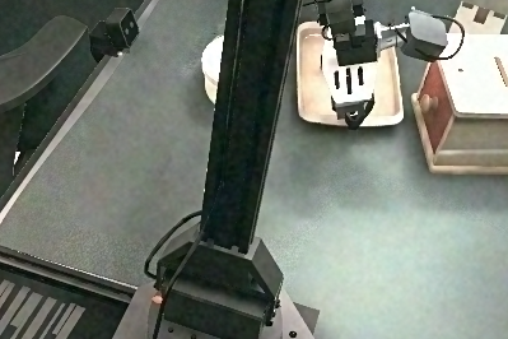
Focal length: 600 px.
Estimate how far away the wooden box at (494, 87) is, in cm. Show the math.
Actual size ≈ 18.5 cm
Edges: (494, 34), (494, 174)
Apparent size = 174 - 34 = 140 px
Depth = focal length · actual size / apparent size = 600 · 18.5 / 140 = 79.3 cm
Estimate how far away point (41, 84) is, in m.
1.030
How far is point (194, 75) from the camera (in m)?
0.905
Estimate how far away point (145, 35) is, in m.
0.957
